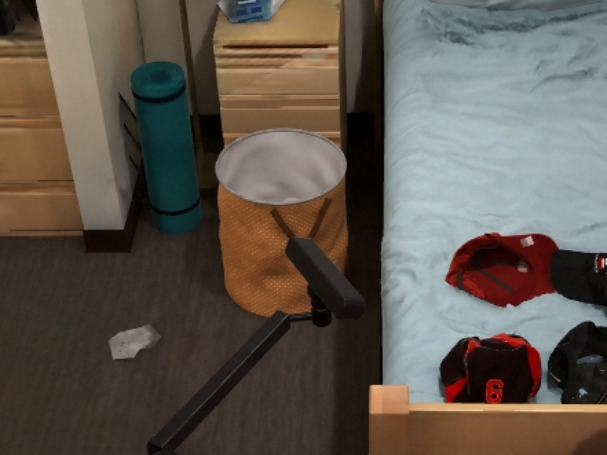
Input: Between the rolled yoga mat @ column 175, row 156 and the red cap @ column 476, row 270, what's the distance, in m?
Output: 1.48 m.
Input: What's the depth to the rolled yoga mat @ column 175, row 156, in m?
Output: 3.55 m.
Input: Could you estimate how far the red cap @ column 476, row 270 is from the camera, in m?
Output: 2.32 m.
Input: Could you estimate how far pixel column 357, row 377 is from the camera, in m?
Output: 3.19 m.
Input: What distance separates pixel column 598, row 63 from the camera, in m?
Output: 2.98 m.
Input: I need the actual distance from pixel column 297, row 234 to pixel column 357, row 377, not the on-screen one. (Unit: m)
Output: 0.44 m.
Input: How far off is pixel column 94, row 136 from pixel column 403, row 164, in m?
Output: 1.17 m.
